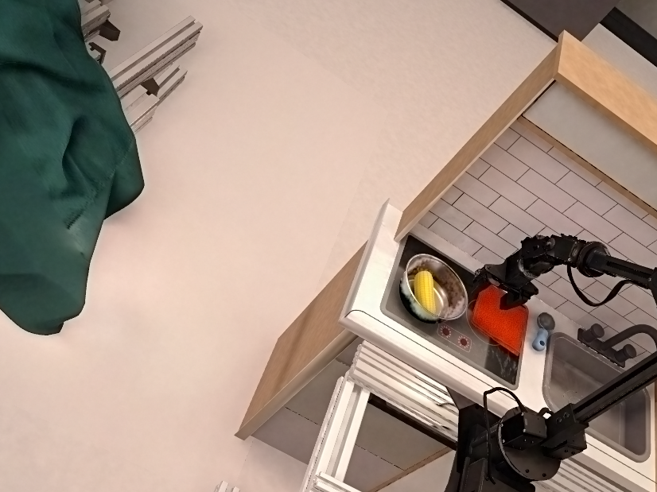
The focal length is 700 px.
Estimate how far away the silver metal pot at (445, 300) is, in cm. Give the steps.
Physical size ~ 11.8 cm
Edges: (402, 276), (466, 308)
Size in pixels = sqrt((466 - 402)**2 + (308 - 276)**2) = 72 px
Distance = focal length * physical size / size in pixels = 700 * 11.8 / 72 = 114.7 cm
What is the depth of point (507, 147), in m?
1.093
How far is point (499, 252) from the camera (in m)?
1.259
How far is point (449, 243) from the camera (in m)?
1.272
